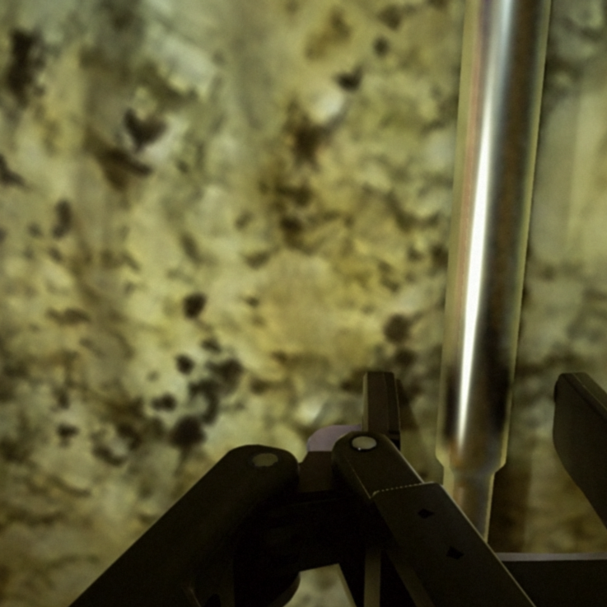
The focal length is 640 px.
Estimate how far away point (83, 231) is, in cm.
15.6
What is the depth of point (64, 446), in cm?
17.3
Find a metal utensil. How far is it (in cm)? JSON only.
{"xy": [501, 141], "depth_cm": 13.4}
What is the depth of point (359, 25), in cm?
14.4
